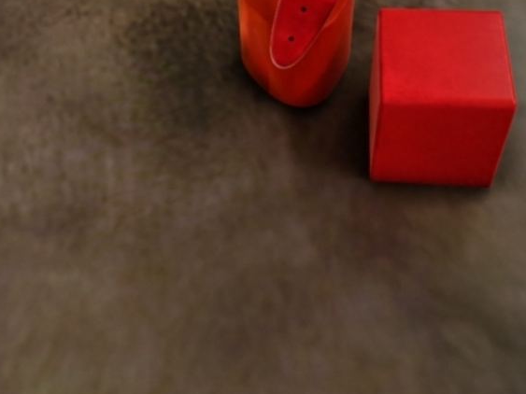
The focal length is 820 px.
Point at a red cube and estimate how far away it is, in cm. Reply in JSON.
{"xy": [464, 110], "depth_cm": 22.1}
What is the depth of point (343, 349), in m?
0.217
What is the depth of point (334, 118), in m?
0.269
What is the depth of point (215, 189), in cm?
25.5
